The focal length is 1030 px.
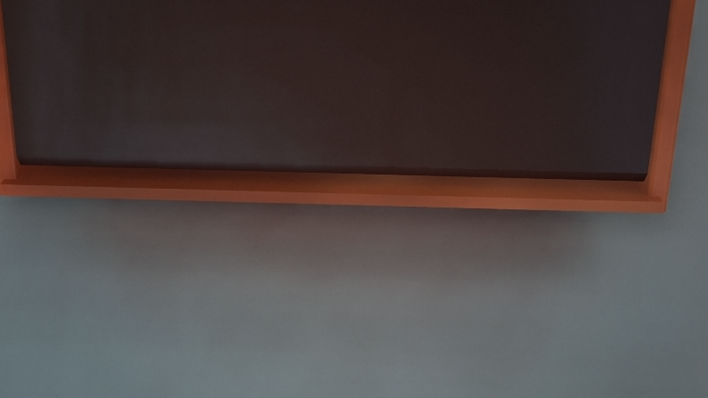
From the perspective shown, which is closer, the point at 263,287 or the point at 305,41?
the point at 305,41

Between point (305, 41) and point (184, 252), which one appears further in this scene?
point (184, 252)

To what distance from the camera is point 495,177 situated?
109 mm

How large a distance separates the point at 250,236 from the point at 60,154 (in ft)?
0.093

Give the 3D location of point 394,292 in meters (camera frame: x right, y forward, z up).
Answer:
(0.005, 0.121, -0.011)

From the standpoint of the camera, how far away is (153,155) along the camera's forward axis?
0.105 m

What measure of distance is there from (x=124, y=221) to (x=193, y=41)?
0.112 ft

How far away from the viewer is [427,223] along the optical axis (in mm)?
127

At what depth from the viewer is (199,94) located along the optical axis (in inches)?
4.03

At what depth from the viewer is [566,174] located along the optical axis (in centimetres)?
10.5

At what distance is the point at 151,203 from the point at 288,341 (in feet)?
0.085

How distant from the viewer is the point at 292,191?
10.4 centimetres

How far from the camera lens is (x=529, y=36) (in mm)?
100

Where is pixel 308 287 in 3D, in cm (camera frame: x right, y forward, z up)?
(-0.5, 12.1, -1.0)

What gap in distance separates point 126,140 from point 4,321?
0.030 metres

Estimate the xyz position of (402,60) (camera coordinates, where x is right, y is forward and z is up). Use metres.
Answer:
(0.005, 0.101, 0.014)

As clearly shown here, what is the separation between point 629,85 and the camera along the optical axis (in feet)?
0.332

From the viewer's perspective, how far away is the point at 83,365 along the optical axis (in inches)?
4.53

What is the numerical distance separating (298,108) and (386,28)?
0.012m

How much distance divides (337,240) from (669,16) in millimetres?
47
